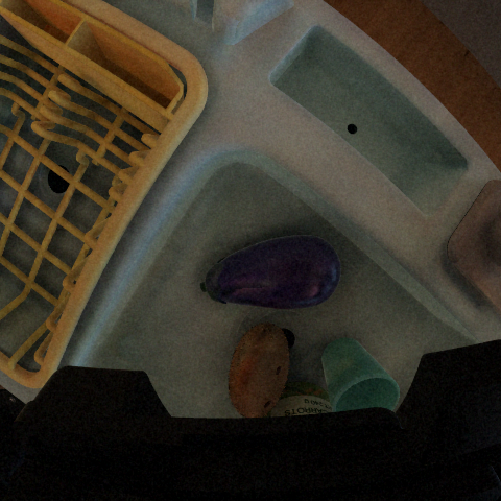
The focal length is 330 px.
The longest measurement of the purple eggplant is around 7.1 cm.
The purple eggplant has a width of 3.5 cm.
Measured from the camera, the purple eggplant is 16.1 cm away.
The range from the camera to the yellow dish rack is 11.9 cm.
